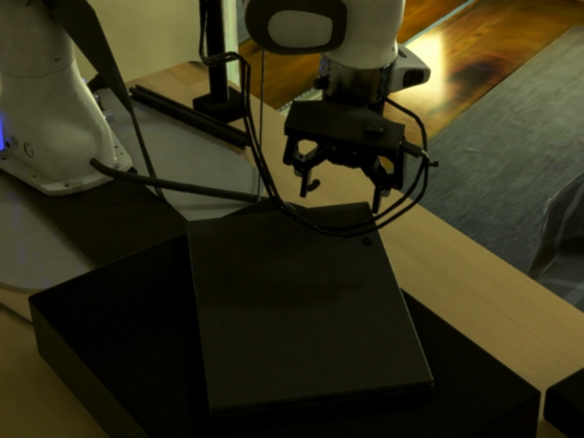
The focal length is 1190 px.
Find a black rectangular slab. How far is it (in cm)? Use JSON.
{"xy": [274, 287], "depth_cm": 135.0}
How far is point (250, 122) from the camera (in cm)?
130.7
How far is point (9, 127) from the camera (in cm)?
174.3
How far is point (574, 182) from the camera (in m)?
2.686
